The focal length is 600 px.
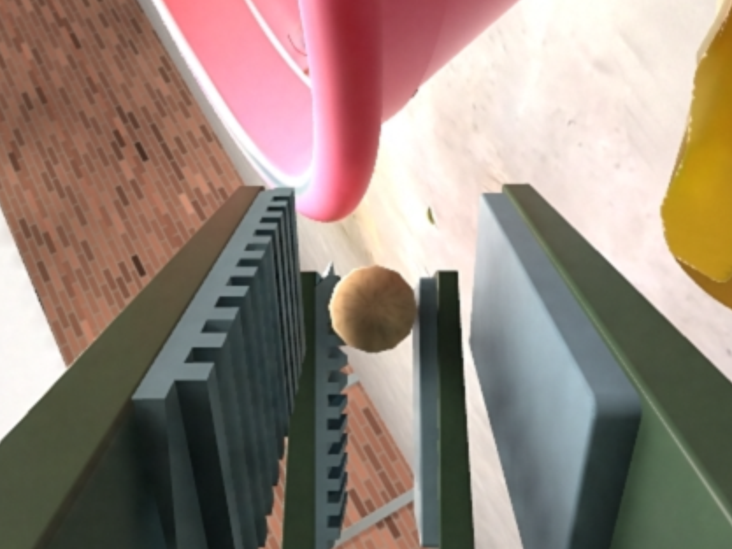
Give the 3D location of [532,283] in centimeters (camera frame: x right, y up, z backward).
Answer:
(1.4, -0.1, -5.1)

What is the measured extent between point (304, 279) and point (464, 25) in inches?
5.81

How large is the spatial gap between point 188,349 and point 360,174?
5.90 inches

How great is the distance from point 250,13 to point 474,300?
14.52 inches

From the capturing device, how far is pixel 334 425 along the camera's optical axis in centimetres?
10.5

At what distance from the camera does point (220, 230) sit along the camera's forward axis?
0.205ft

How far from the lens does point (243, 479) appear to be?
1.82 inches

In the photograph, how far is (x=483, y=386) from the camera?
0.240 feet

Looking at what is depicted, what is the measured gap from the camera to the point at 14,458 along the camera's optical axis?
0.100 ft

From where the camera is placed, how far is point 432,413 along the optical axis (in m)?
0.099

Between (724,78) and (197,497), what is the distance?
291 mm

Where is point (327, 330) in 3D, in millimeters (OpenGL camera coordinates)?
(-7, -10, -101)

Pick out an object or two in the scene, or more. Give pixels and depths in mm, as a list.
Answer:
- tan peanut pod (378, 297): 85 mm

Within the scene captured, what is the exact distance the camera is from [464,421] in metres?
0.098

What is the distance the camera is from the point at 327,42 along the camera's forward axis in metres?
0.138
